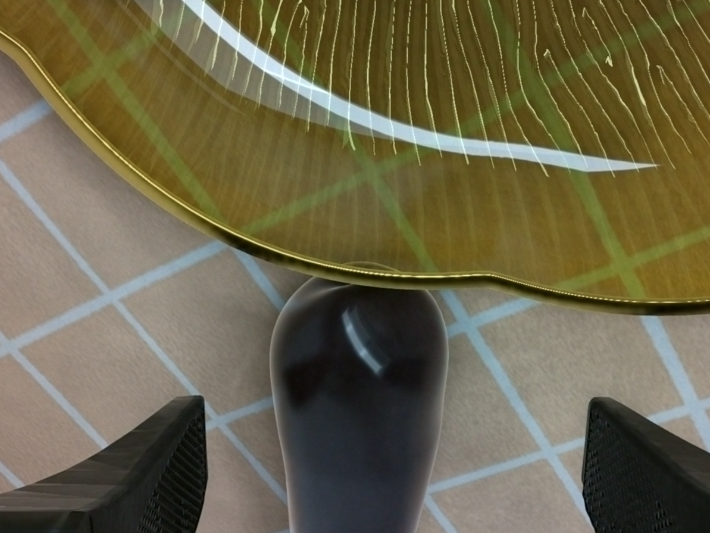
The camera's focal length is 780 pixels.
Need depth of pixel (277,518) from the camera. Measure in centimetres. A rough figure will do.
24

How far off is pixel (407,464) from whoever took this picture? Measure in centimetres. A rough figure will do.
17

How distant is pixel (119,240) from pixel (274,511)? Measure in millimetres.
101

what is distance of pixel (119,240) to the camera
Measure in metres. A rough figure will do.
0.20

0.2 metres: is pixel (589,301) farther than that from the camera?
nope

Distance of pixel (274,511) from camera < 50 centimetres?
yep

